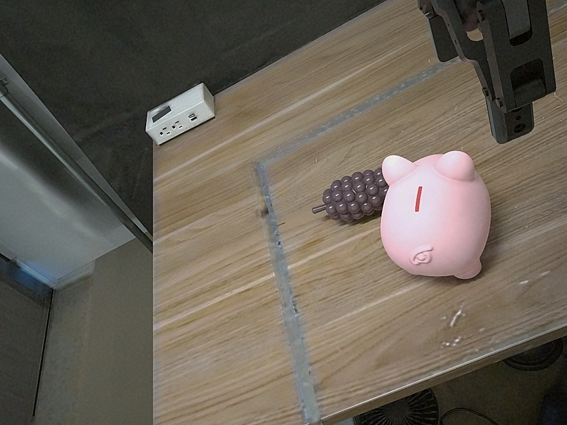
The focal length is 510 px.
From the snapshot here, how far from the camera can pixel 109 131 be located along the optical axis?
1112mm

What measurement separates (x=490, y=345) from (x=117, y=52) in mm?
837

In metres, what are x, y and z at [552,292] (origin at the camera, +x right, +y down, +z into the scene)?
(0.286, 0.085, 0.545)

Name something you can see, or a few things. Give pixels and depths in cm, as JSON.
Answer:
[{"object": "dark purple toy grapes", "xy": [350, 199], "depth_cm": 67.8}, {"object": "pink piggy bank", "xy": [422, 227], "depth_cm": 53.9}, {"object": "white power outlet box", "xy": [166, 124], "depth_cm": 103.4}]

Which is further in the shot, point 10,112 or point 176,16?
point 10,112

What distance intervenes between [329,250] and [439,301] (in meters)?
0.172

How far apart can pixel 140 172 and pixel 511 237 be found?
86.4 centimetres

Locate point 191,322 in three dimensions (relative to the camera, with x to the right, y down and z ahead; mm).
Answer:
(-133, 160, 745)

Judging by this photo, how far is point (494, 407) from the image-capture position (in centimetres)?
130.5

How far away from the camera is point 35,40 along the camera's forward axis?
3.080 ft

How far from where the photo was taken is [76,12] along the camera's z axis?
36.38 inches

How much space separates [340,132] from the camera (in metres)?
0.847

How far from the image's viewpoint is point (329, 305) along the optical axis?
65.8 centimetres

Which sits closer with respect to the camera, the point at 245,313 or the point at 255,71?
the point at 245,313

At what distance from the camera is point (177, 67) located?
3.446ft

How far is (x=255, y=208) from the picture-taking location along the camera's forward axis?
2.717ft

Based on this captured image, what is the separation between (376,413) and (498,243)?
35.99 inches

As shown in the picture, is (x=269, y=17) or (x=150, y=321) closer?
(x=269, y=17)
